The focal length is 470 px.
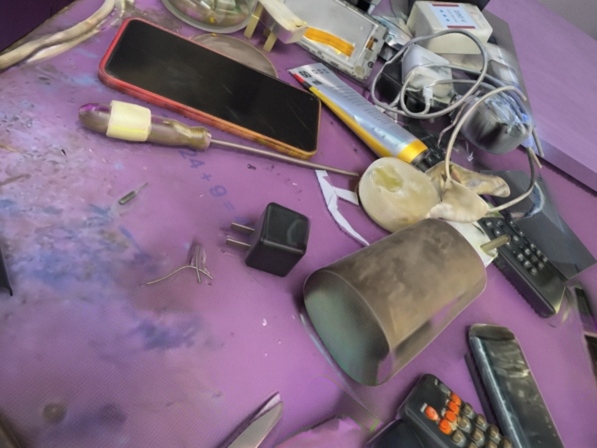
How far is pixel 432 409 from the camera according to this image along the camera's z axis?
263 mm

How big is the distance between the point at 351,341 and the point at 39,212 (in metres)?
0.181

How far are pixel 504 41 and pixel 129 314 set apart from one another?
0.632m

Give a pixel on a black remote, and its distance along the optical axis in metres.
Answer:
[510,374], 0.312 metres

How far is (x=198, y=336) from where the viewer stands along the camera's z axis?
0.247m

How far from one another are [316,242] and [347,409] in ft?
0.364

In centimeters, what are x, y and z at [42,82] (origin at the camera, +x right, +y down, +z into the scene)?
(-16.4, -9.0, 30.1)

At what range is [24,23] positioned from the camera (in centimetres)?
71.1

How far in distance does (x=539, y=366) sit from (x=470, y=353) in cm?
6.5

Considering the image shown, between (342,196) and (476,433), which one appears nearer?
(476,433)

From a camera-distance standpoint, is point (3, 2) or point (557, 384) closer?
point (557, 384)

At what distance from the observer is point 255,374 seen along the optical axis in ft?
0.816

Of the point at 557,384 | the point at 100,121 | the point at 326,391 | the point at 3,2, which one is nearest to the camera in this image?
the point at 326,391

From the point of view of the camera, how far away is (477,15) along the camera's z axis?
1.674ft

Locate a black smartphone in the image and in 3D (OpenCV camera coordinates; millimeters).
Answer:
(259,98), at (-31, -99, 371)

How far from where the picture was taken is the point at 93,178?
27.6 cm

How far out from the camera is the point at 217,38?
408 millimetres

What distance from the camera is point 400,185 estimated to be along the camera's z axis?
36.9 centimetres

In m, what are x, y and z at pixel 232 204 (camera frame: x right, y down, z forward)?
(-0.043, -0.013, 0.310)

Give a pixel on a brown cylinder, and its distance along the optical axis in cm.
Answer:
(363,319), 24.8 cm

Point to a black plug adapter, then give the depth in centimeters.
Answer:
(271,250), 26.8 centimeters
